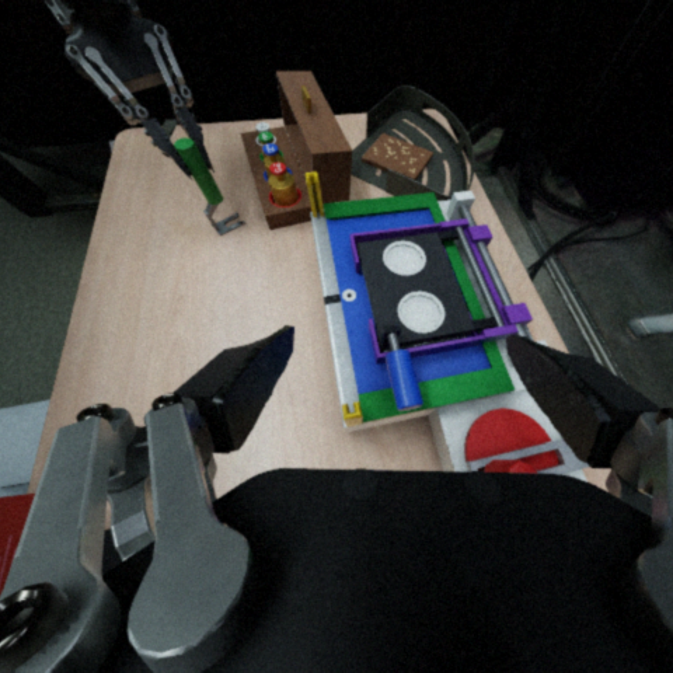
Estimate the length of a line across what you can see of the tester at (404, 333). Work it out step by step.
Real span ≈ 20.4 cm
Edge pixels: (331, 345), (531, 314)
Apparent span = √((531 − 331)² + (345 − 314)²) = 202 px
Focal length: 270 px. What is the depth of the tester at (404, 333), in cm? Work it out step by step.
Distance from the camera = focal length × real span / apparent span = 270 × 20.4 / 202 = 27.3 cm
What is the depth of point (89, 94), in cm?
97.8
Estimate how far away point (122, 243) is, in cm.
38.0
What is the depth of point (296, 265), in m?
0.380
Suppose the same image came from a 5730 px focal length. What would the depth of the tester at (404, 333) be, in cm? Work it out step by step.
Distance from the camera = focal length × real span / apparent span = 5730 × 20.4 / 202 = 578.7 cm
